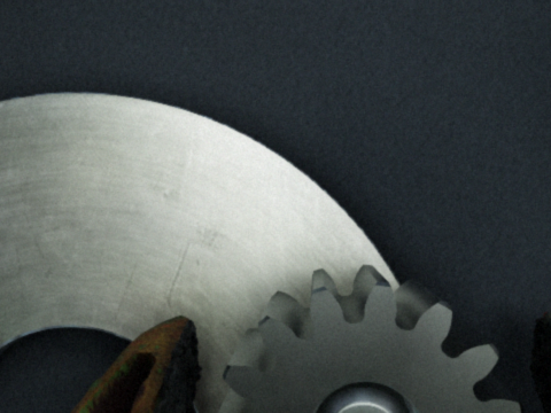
Of point x=184, y=92 and the silver gear @ x=290, y=348, the one with the larger depth is point x=184, y=92.
The 3D distance between point x=38, y=216 and the silver gear @ x=290, y=348 comes to 2 inches.
In this image, the depth of point x=14, y=318 is roughly 4 inches.
From the lens, point x=479, y=255 is about 4 inches away.
Point x=260, y=226 sits 4 inches from the camera.
Judging by eye, point x=61, y=230 is 4 inches from the camera.
The range from the camera to point x=38, y=216 is 4 inches.
